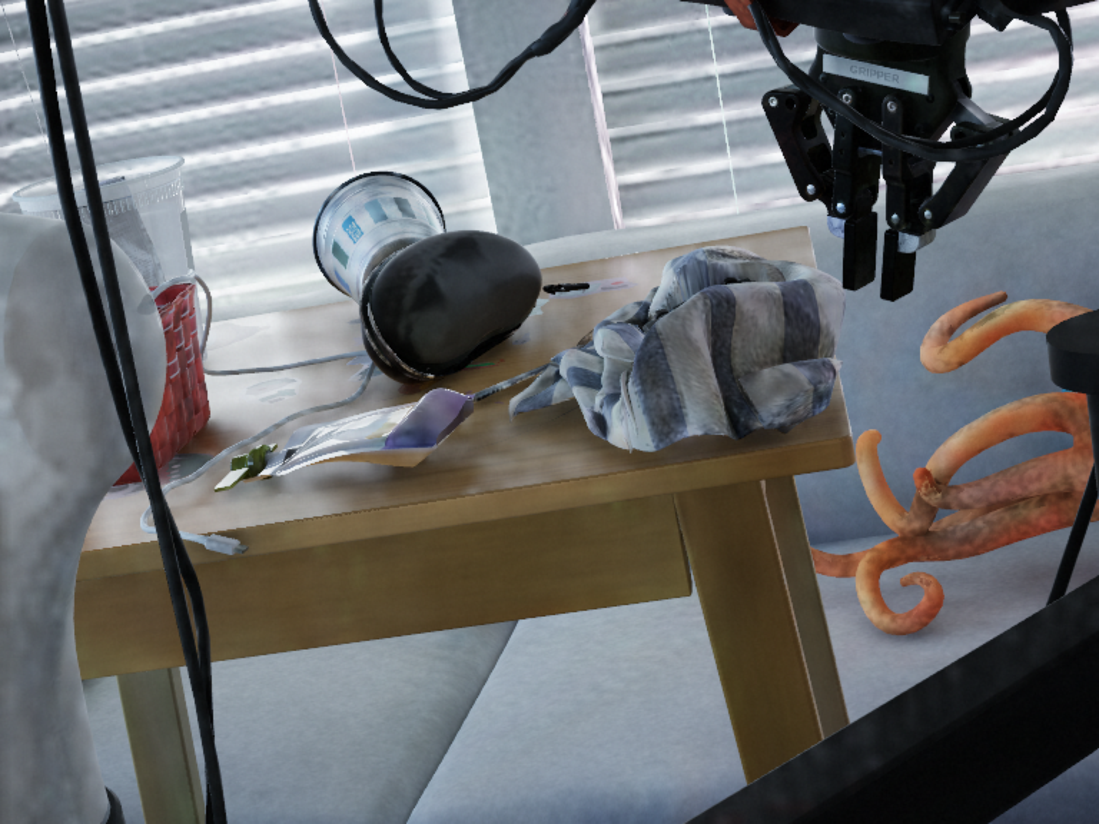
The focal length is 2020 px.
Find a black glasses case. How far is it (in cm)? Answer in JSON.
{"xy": [421, 314], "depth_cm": 120.7}
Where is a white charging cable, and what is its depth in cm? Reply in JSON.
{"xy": [364, 385], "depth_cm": 122.8}
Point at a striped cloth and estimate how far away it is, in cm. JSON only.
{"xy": [779, 381], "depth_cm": 99.3}
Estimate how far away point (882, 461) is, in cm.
229.5
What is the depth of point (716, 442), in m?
1.008
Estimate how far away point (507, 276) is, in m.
1.262
